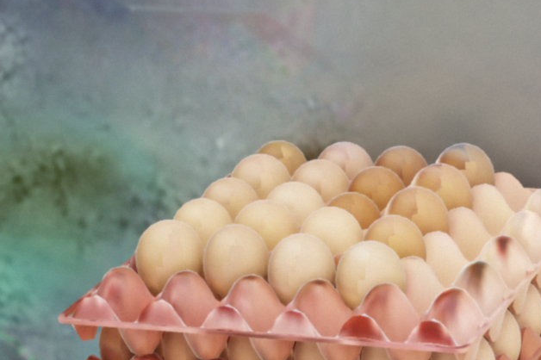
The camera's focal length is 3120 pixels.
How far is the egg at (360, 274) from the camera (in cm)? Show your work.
Real span: about 4.4 cm
Endpoints: (336, 282), (401, 262)
Apparent span = sqrt((401 - 336)^2 + (282 - 262)^2) = 68 px
Distance from the camera = focal length * real span / apparent span = 3120 * 4.4 / 68 = 201.9 cm
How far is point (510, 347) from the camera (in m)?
2.003
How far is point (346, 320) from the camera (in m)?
1.991
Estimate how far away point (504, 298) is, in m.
1.998
